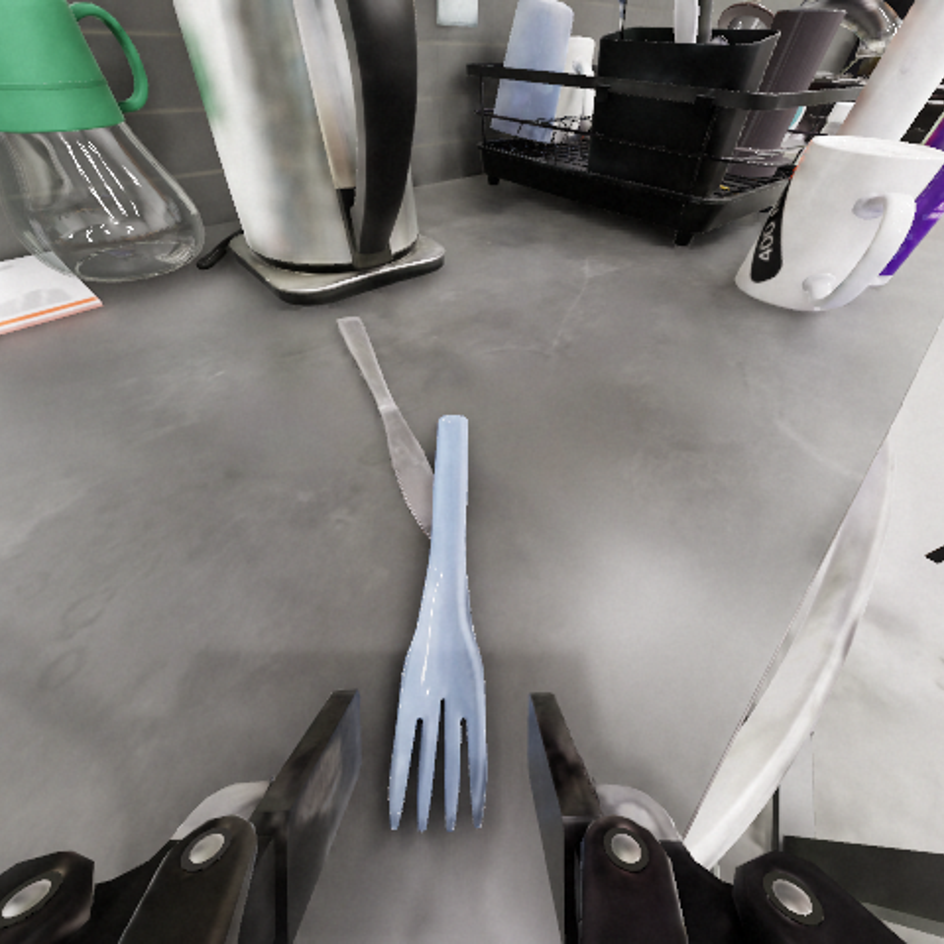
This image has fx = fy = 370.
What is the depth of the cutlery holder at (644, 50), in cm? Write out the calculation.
Actual size ≈ 15.2 cm
Edges: (597, 54), (768, 61)
Size in pixels = sqrt((768 - 597)^2 + (61 - 54)^2) = 171 px
Depth = focal length * actual size / size in pixels = 370 * 15.2 / 171 = 32.9 cm
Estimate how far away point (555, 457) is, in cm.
20.5
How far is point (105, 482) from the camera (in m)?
0.184
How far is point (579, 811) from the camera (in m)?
0.061
